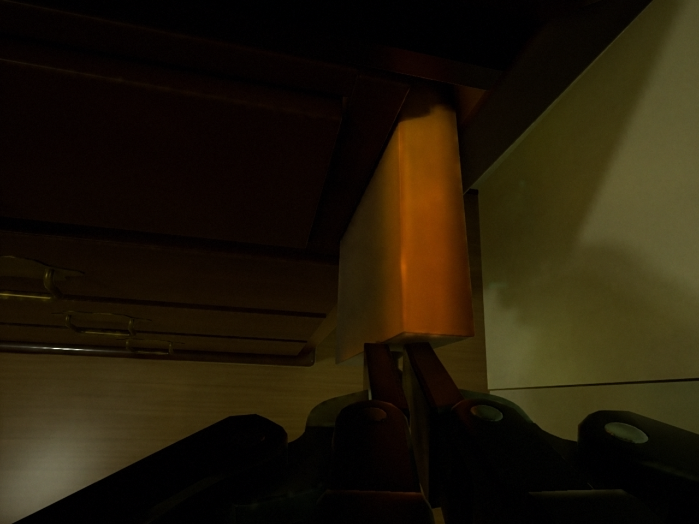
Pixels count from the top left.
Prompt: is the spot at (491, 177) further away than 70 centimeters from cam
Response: Yes

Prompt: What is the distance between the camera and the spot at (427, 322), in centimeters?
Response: 9

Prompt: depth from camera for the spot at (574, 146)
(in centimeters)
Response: 72

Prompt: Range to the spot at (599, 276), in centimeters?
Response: 61

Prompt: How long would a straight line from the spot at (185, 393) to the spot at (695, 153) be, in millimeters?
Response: 921

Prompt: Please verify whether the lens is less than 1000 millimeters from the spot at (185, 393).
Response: Yes

